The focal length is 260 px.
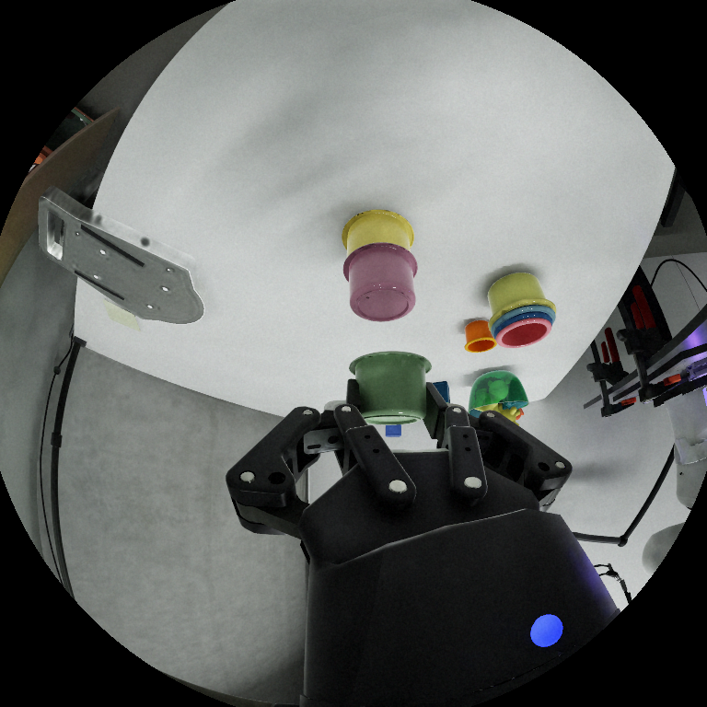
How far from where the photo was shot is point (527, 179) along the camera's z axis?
0.14m

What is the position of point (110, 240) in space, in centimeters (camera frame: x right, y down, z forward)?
(-25.2, -11.7, 16.2)

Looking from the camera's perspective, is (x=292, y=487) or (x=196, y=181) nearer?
(x=292, y=487)

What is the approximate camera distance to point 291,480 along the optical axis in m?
0.07

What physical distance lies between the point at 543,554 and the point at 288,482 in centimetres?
7.1

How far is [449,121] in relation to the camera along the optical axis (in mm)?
108

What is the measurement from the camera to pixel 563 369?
20.47 inches

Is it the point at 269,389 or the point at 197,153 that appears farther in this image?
the point at 269,389

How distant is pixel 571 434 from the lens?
73.3cm

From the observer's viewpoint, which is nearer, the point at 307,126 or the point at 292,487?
the point at 292,487

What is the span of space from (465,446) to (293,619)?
1726 mm

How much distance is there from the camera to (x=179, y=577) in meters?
0.53

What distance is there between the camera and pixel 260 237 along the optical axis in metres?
0.21

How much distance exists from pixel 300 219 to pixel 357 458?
0.638ft

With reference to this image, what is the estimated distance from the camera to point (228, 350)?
1.542 feet

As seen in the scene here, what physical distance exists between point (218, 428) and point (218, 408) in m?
0.08

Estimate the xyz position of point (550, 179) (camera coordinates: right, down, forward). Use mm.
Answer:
(157, -138, 127)
